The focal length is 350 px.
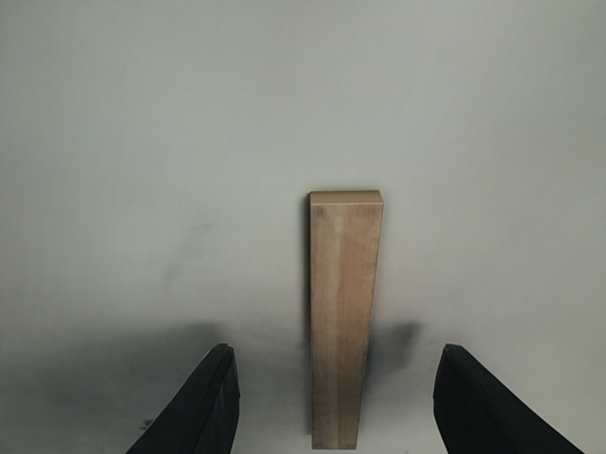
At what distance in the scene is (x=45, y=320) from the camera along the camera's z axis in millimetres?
115

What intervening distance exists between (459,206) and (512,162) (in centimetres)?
1.6

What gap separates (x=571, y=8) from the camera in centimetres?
6.9

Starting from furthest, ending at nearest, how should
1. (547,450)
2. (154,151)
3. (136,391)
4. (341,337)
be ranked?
1. (136,391)
2. (341,337)
3. (154,151)
4. (547,450)

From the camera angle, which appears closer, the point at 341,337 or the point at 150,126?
the point at 150,126

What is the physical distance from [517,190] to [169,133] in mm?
86

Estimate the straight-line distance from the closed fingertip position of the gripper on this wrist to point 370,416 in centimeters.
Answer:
5.2

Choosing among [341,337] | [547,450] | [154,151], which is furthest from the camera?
[341,337]

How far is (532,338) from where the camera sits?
11.5cm

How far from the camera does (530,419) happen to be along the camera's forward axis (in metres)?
0.070

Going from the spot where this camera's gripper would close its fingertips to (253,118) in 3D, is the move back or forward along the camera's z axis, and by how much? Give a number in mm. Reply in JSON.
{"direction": "back", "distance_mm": 21}

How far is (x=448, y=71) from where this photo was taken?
75 mm

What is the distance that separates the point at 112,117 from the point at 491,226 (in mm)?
98

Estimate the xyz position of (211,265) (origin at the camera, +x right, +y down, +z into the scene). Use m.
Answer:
(-0.026, 0.011, 0.102)

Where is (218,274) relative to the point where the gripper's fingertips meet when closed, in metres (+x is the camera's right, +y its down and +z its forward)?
(-0.034, -0.029, 0.002)

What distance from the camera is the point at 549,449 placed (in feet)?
0.209

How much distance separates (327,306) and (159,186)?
0.055 meters

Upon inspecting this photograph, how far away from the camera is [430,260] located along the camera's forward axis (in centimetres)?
10.0

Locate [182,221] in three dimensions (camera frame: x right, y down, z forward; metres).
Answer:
(-0.032, -0.001, 0.095)

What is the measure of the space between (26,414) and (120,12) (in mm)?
157

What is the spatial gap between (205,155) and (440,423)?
93mm

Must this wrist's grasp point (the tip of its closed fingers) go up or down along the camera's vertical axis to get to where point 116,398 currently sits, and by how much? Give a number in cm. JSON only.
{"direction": "down", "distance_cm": 2.3}

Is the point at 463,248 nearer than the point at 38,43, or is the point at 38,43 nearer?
the point at 38,43

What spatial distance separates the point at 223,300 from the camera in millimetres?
109

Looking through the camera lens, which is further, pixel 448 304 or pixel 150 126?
pixel 448 304

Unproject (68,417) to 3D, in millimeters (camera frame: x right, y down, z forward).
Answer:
(-95, 77, 143)

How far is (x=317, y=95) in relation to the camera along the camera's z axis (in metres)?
0.078
